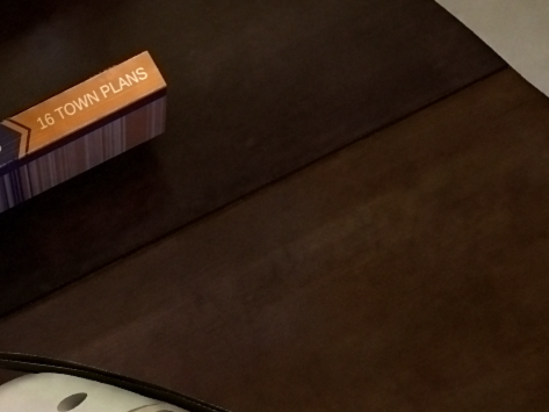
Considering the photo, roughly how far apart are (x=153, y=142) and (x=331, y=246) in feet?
0.421

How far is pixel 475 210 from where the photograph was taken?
64.87 inches

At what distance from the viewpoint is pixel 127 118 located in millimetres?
1530

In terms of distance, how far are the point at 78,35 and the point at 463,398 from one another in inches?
13.02

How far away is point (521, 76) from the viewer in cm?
166.9

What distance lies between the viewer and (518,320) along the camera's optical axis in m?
1.634

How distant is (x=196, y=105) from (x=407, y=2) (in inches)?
5.91

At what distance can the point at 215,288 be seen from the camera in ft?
5.333

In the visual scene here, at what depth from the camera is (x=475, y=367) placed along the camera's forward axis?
162.6 cm

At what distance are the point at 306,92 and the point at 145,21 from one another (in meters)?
0.111

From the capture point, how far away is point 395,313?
163.0 cm

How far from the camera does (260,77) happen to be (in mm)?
1660

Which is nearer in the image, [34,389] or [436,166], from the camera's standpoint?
[34,389]

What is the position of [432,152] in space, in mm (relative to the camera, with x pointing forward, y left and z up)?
(1654, -98, 33)

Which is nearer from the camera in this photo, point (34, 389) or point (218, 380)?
point (34, 389)

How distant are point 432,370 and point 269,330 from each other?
0.336 ft

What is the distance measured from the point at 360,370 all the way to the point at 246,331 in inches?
2.90

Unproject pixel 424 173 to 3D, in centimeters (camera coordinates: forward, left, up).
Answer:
(165.1, -9.3, 2.0)

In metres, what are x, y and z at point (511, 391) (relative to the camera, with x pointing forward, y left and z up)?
(1.624, -0.145, -0.114)

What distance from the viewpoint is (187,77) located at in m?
1.657
